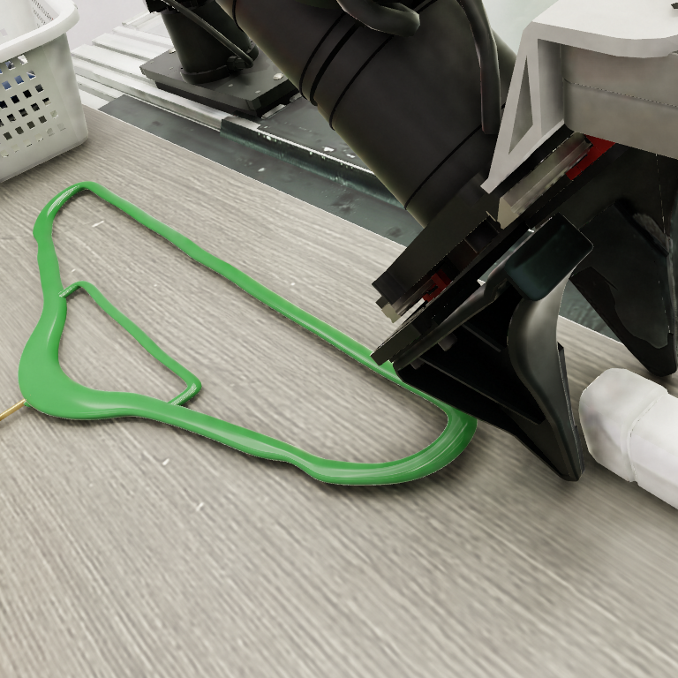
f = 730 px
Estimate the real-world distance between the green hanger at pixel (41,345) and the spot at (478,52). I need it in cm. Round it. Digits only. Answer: 31
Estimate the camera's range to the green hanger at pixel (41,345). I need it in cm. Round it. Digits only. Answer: 42
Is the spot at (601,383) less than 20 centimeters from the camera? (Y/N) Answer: N
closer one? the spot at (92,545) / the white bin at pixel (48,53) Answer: spot at (92,545)
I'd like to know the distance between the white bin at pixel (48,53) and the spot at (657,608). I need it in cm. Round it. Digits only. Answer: 56
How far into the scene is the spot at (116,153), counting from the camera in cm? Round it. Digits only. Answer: 61
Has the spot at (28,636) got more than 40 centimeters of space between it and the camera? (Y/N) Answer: N
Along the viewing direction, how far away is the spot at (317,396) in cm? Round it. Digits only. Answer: 34
